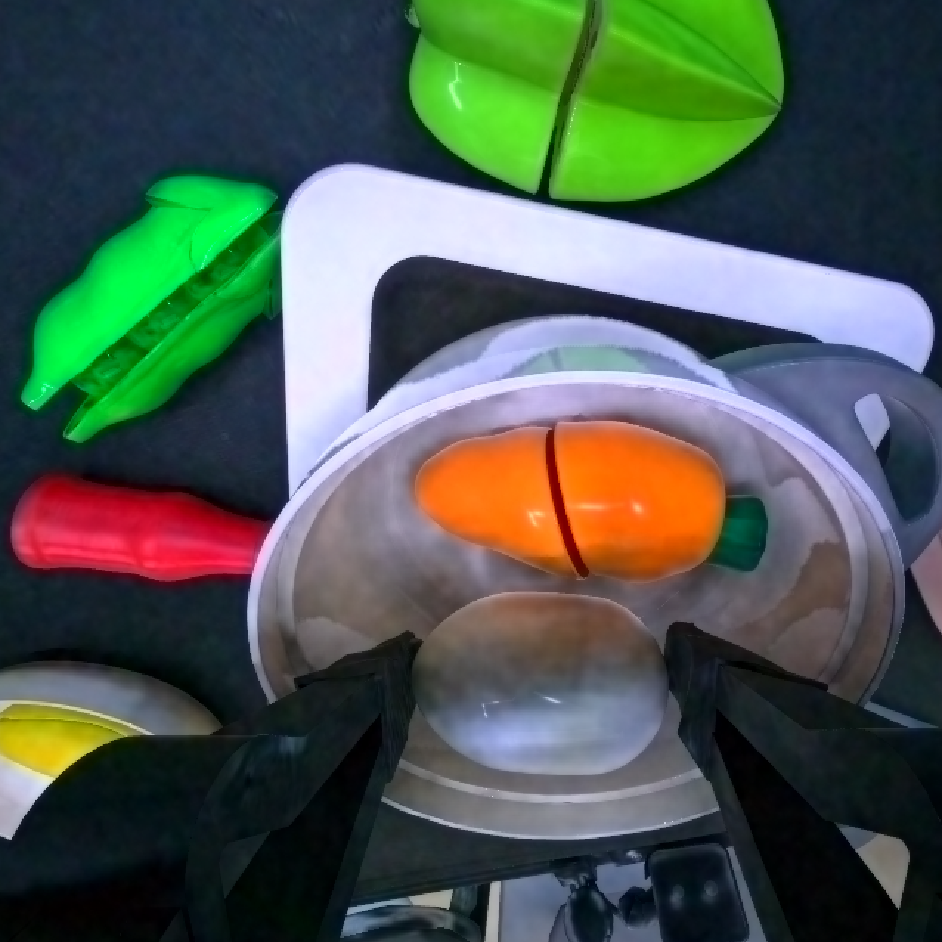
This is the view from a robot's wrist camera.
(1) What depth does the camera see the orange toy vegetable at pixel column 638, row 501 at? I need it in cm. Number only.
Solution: 10.9
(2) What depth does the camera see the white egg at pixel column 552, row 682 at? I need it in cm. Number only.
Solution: 10.5
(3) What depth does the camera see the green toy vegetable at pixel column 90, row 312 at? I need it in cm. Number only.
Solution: 13.3
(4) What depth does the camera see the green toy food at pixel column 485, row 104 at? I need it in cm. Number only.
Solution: 10.5
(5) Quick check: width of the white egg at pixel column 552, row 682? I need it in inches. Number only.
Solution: 1.4
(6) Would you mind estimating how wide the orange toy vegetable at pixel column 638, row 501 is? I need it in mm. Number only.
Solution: 32
